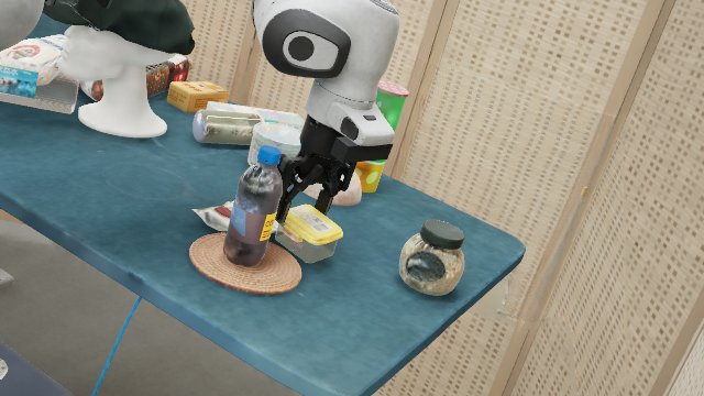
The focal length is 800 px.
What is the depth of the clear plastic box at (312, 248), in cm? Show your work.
Physical size ~ 8.9 cm
Opposite edges: (275, 237), (333, 254)
Apparent size = sqrt((333 - 275)**2 + (254 - 237)**2) = 60 px
Distance = focal length * physical size / apparent size = 800 * 8.9 / 60 = 118.7 cm
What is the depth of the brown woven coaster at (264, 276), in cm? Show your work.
Physical size ~ 15.5 cm
Opposite edges: (189, 253), (301, 275)
Apparent size = sqrt((301 - 189)**2 + (275 - 253)**2) = 114 px
Distance = focal length * physical size / apparent size = 800 * 15.5 / 114 = 108.8 cm
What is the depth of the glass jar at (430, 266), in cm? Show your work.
Physical size ~ 9.3 cm
Opposite edges: (400, 256), (460, 277)
Apparent size = sqrt((460 - 400)**2 + (277 - 256)**2) = 64 px
Distance = focal length * physical size / apparent size = 800 * 9.3 / 64 = 116.3 cm
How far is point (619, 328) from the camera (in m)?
1.407
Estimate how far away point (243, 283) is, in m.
1.038
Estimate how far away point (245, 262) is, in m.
1.067
